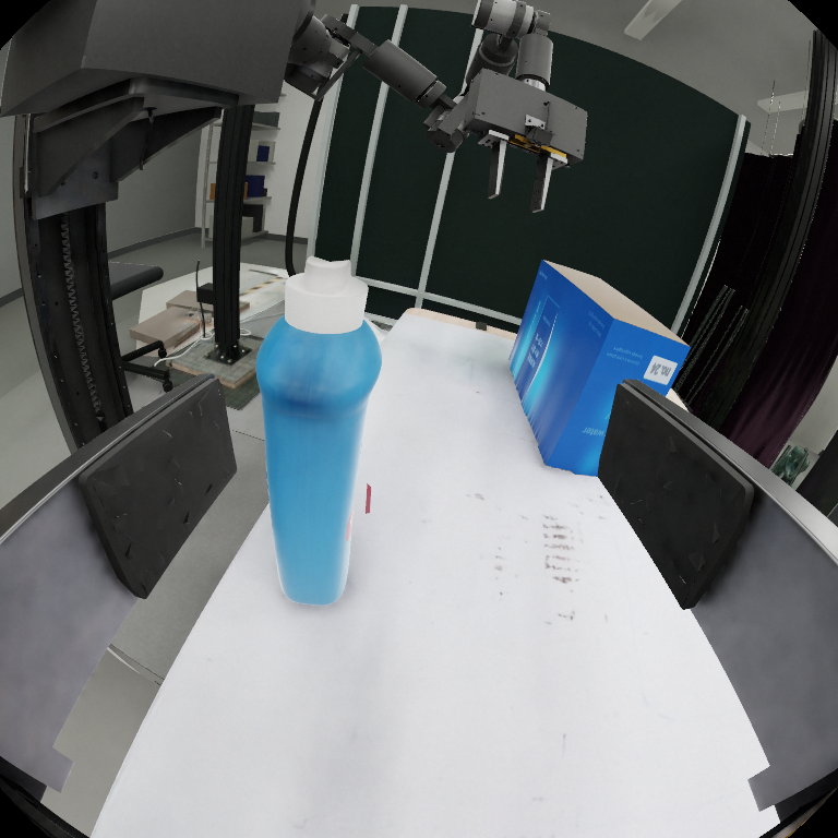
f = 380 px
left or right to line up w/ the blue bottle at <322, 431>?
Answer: The side of the gripper that the blue bottle at <322, 431> is on is the left.
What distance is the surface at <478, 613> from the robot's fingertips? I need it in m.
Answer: Straight-line range from the fingertips to the surface at <478, 613>: 0.203 m.
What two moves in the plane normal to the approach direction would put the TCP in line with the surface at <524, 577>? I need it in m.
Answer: Lining the jaws up with the surface at <524, 577> requires a translation of 0.078 m right and 0.180 m down.
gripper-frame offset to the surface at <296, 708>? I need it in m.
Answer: The hand-frame displacement from the fingertips to the surface at <296, 708> is 0.066 m left, 0.173 m down and 0.009 m forward.
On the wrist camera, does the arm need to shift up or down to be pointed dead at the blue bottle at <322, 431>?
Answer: In the gripper's camera frame, the direction toward the blue bottle at <322, 431> is down.
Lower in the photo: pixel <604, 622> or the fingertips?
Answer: Pixel <604, 622> is lower in the photo.
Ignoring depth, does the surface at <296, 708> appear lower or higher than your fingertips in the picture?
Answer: In the picture, the surface at <296, 708> appears lower than the fingertips.
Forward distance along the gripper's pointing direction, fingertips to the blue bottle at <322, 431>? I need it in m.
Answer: Only counting the approach direction, the blue bottle at <322, 431> is forward of the fingertip plane by 0.052 m.
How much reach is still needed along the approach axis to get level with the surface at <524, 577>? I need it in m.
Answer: The forward offset of the surface at <524, 577> from the gripper's fingertips along the tool axis is 0.122 m.
